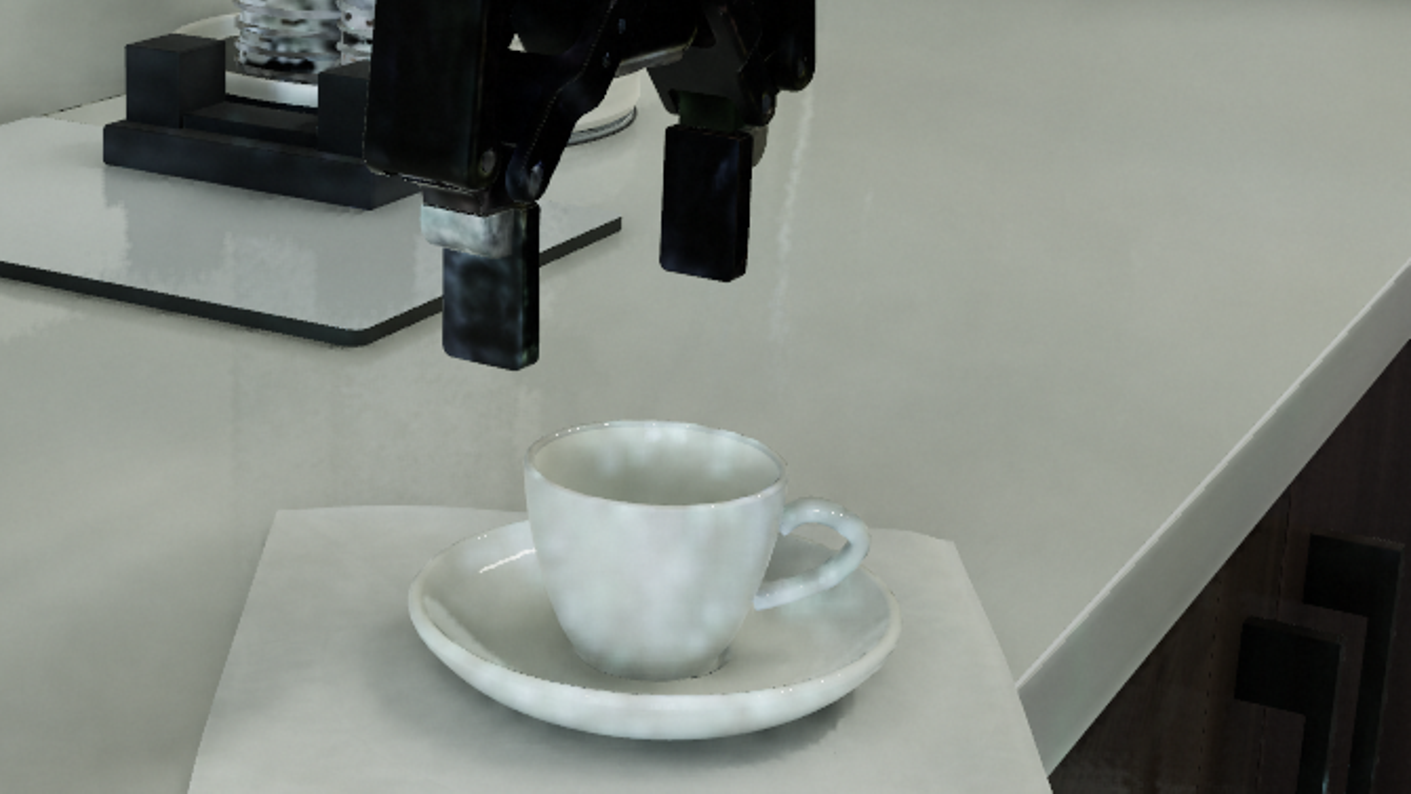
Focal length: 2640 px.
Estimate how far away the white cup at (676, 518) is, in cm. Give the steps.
Real size ≈ 6.6 cm
Edge pixels: (552, 602), (776, 452)
Size in pixels = √((776 − 552)² + (602 − 452)²) = 270 px
Depth = focal length × real size ÷ size in pixels = 2640 × 6.6 ÷ 270 = 64.5 cm
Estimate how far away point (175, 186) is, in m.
1.072
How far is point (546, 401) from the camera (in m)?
0.845
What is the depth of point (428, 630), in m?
0.610
